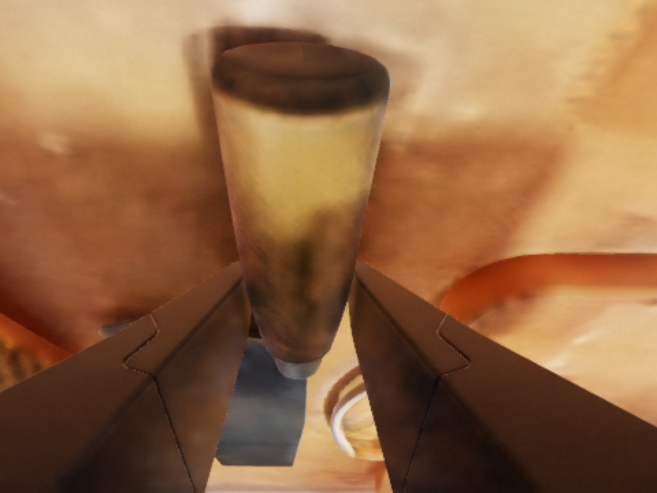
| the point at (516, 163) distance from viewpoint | 9 centimetres |
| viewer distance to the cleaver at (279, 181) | 6 centimetres |
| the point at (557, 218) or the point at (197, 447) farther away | the point at (557, 218) |
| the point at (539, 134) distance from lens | 9 centimetres |
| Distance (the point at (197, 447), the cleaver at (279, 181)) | 5 centimetres |
